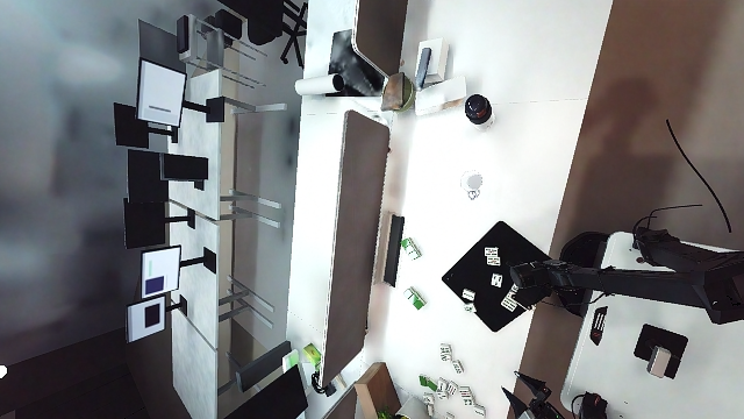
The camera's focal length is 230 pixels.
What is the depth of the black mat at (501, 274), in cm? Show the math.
Actual span ≈ 32.8 cm
Edges: (474, 302), (532, 244)
Span in the image = √((532 − 474)² + (302 − 244)²) = 82 px
Distance from the camera = focal length × actual span ÷ span in the image = 230 × 32.8 ÷ 82 = 92.0 cm
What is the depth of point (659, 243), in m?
0.553
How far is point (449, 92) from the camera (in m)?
0.880
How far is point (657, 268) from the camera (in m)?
0.663
